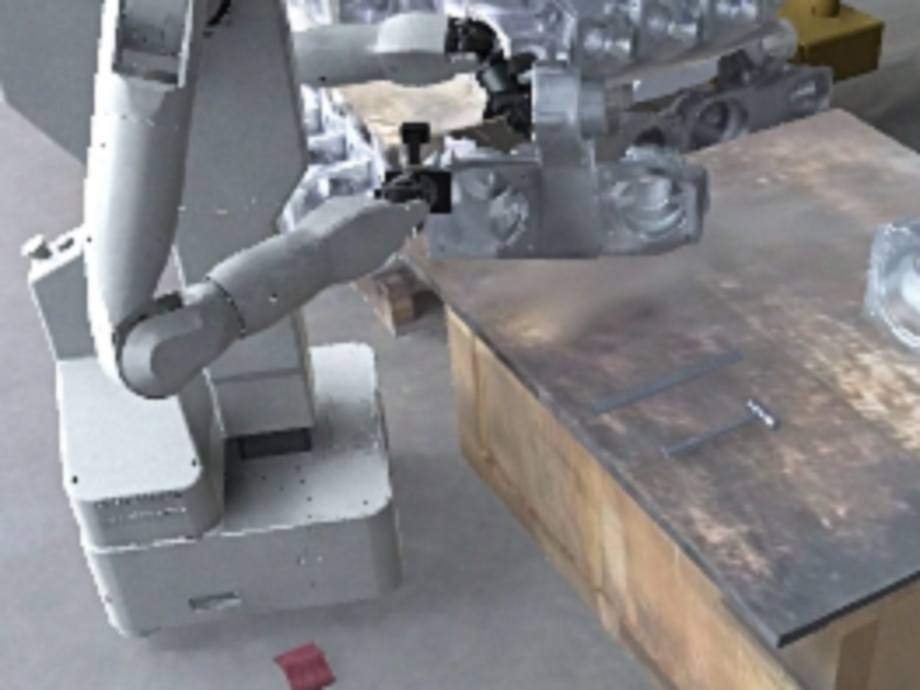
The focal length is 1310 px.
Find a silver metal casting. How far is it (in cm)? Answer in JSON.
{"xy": [571, 197], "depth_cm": 211.5}
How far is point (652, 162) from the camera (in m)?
2.093
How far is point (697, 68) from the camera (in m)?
3.600
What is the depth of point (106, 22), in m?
1.528
